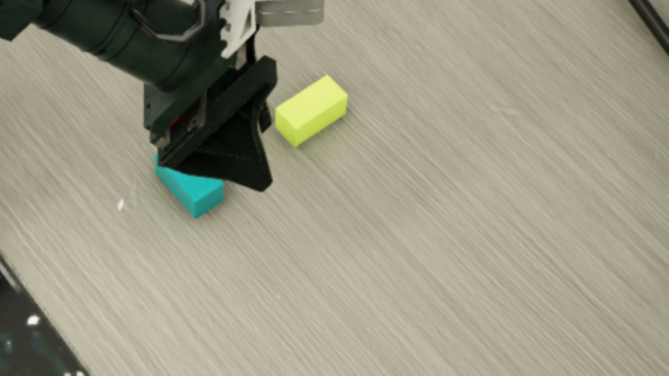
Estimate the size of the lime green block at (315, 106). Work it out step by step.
Physical size ≈ 5.7 cm
Endpoints: (279, 131), (343, 89)
Apparent size = √((343 - 279)² + (131 - 89)²) = 77 px
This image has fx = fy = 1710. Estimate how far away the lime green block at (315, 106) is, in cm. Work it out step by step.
Depth = focal length · physical size / apparent size = 1710 · 5.7 / 77 = 126.6 cm
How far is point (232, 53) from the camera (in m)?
1.04
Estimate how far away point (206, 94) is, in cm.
107.1
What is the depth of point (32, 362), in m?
1.19
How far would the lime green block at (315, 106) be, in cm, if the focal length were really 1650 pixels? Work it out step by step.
Depth = focal length · physical size / apparent size = 1650 · 5.7 / 77 = 122.1 cm
